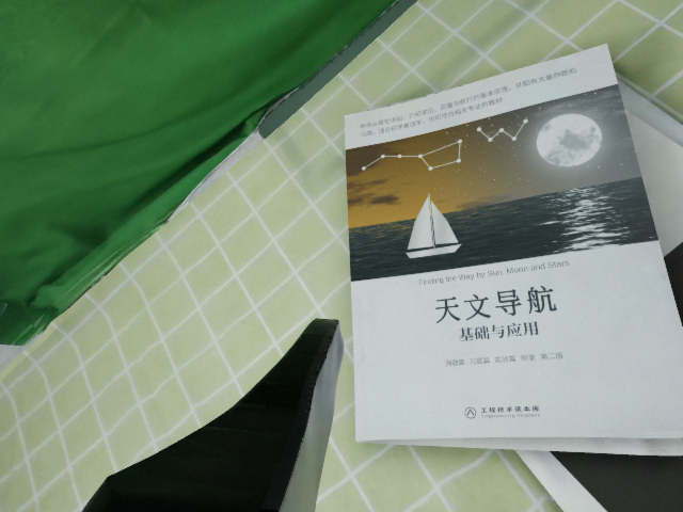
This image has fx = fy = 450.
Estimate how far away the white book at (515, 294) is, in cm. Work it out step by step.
Actual size: about 23.9 cm
Opposite edges: (507, 72), (521, 437)
Apparent size = sqrt((521 - 507)^2 + (437 - 72)^2) = 365 px
Depth = focal length * actual size / apparent size = 450 * 23.9 / 365 = 29.5 cm
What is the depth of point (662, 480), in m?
0.252
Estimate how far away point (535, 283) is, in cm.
27.6
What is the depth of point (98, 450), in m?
0.417
